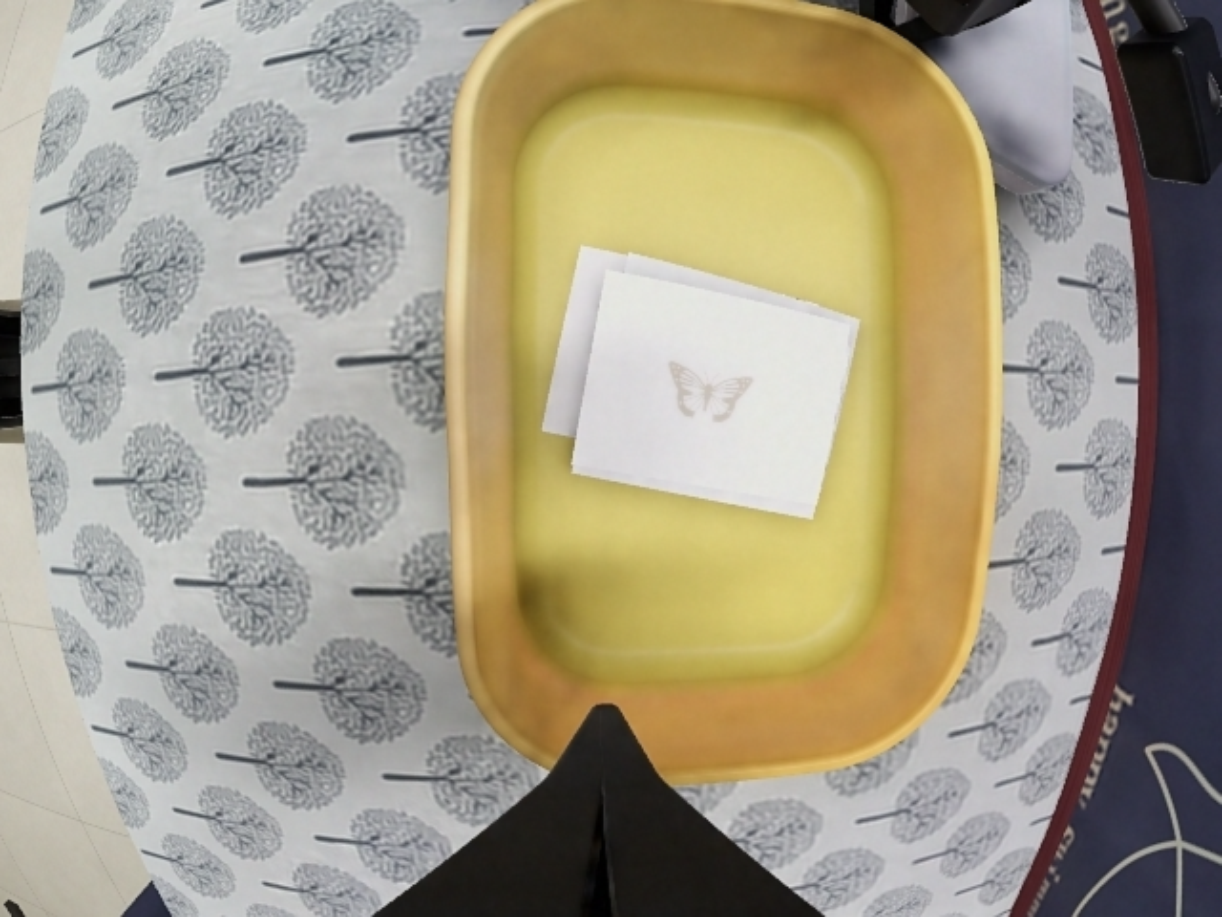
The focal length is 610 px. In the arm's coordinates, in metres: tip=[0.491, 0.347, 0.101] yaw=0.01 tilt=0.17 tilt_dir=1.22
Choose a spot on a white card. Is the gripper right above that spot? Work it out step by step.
White card: pixel (753, 428)
Where the gripper would land: (589, 558)
Offset right in the picture ≈ 0.057 m
Offset up in the picture ≈ 0.048 m
Picture right, in the arm's axes = (cos(yaw), sin(yaw)) = (cos(0.01), sin(0.01)) = (1.000, 0.010)
Picture up, in the arm's axes = (-sin(yaw), cos(yaw)) = (-0.010, 1.000)
Move = offset right · picture right + offset up · picture up = 0.057 · (1.000, 0.010) + 0.048 · (-0.010, 1.000) = (0.057, 0.049) m
Goal = tip + move = (0.491, 0.347) + (0.057, 0.049) = (0.548, 0.396) m
Length of the move = √(0.057² + 0.049²) = 0.075 m
Lined up (within 0.02 m)? 0.075 ≥ 0.02, so no
